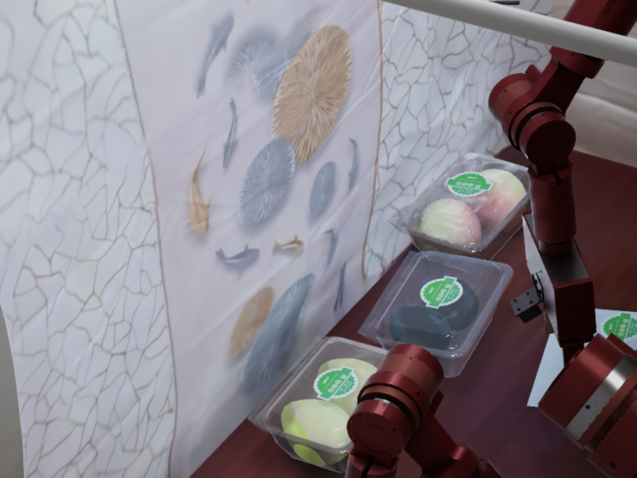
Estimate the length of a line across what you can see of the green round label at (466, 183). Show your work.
Real span ≈ 5.1 cm
Edge pixels: (449, 190), (487, 177)
Span in the image = √((487 − 449)² + (190 − 177)²) = 40 px
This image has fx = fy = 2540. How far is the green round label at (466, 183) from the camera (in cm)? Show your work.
Depth = focal length × real span / span in the image = 2540 × 5.1 / 40 = 323.9 cm
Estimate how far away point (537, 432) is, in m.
2.884
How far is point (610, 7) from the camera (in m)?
2.609
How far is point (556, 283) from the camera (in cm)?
270.0
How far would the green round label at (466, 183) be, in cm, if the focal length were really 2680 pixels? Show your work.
Depth = focal length × real span / span in the image = 2680 × 5.1 / 40 = 341.7 cm
